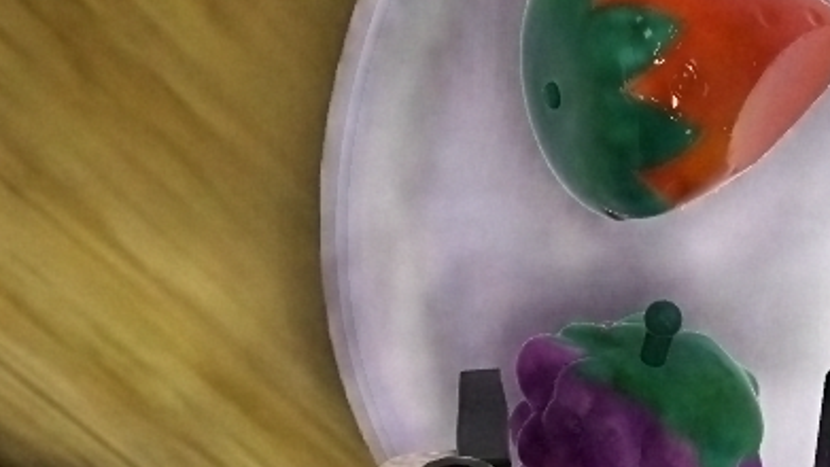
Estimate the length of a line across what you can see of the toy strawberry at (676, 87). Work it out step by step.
Real size ≈ 4.7 cm
Edges: (520, 36), (791, 126)
Apparent size = √((791 - 520)² + (126 - 36)²) = 286 px
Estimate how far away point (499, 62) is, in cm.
17.2
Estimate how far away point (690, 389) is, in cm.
16.7
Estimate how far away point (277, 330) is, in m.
0.205
